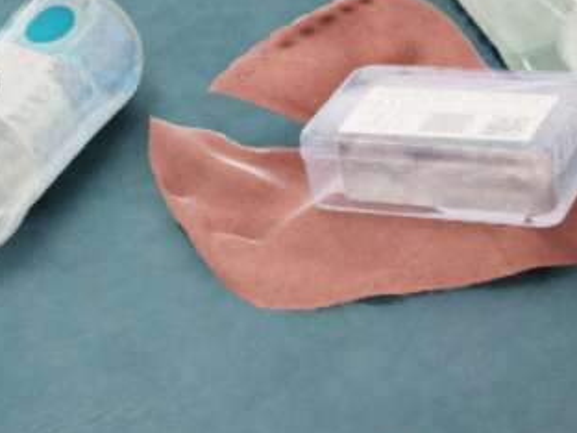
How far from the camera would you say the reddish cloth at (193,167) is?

Roughly 65.1cm

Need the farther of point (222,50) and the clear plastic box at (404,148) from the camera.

Point (222,50)

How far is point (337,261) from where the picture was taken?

Roughly 60.5cm

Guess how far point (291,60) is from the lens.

Roughly 63.5cm

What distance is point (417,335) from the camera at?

Roughly 57.5cm

